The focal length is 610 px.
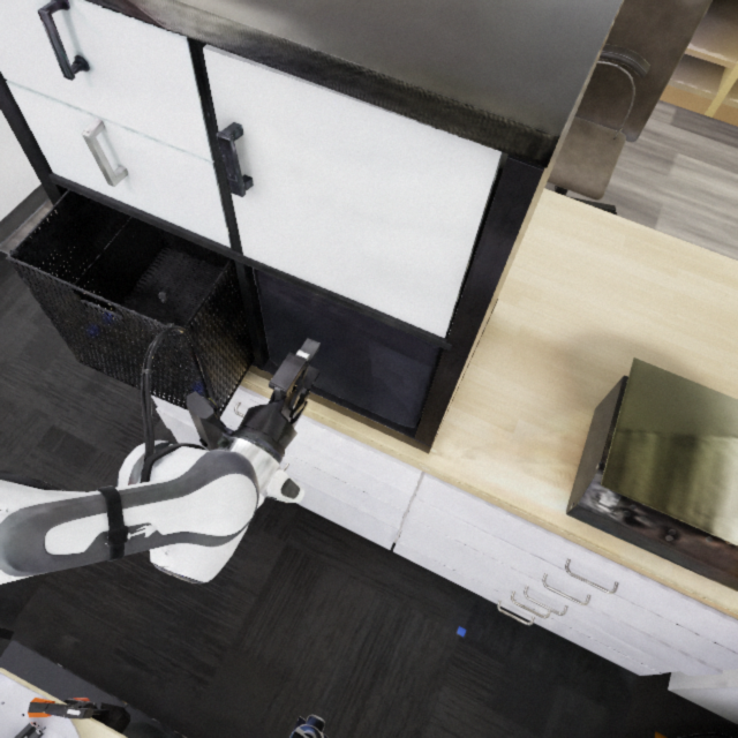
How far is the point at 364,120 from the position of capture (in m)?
0.609

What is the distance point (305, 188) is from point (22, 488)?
44.2 centimetres

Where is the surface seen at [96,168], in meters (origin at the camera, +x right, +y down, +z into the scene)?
(-0.407, -0.299, 0.904)

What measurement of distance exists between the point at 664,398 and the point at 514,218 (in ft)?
2.069

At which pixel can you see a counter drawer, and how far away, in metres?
[378, 466], 1.283 metres

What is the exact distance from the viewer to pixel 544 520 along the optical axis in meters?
1.147

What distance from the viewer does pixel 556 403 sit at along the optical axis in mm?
1272

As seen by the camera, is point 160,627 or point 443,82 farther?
point 160,627

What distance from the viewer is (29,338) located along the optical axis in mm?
2253

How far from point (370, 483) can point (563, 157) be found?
149.3cm

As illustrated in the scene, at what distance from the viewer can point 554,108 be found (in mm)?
542

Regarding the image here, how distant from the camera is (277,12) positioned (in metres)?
0.588

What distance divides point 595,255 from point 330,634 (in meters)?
1.309

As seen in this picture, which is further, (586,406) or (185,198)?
(586,406)

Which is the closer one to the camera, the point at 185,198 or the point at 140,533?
the point at 140,533

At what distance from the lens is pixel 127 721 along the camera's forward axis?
1107mm

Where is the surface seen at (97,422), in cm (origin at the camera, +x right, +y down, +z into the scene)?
(-94.4, 18.6, 210.5)

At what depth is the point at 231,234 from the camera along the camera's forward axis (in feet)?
2.894
